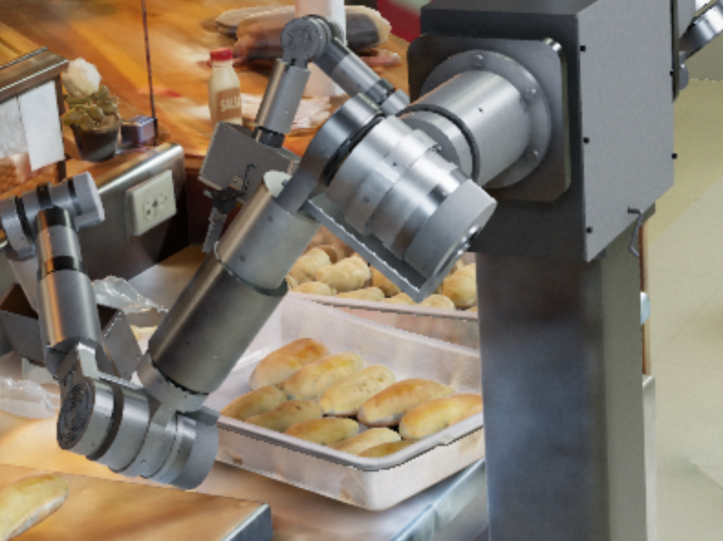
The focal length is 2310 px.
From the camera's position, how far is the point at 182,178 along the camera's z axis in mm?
3560

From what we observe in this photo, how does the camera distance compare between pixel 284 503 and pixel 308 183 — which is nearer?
pixel 308 183

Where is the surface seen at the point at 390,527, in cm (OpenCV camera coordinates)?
(3.3, 29.0, 260.7)

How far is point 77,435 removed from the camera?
2183 millimetres

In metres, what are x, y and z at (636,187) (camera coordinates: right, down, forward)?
(0.288, -0.087, 2.424)

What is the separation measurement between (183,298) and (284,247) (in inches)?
4.59

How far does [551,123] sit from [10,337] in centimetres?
71.8

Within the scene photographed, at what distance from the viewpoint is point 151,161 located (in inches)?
137.17

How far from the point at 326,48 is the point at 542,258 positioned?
729mm

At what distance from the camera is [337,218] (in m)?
2.10

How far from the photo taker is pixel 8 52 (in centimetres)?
427.8

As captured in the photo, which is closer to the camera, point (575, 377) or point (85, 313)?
point (85, 313)

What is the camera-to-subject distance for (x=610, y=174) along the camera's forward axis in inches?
92.51

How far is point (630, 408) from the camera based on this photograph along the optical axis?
8.260ft

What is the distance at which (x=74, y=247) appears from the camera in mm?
2370

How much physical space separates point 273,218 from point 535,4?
38.1cm

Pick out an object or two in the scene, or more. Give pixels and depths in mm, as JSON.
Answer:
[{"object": "potted plant", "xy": [81, 86], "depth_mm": 3488}, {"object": "cream power outlet", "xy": [160, 201], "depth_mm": 3491}, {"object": "bread roll", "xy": [33, 507], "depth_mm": 2552}]
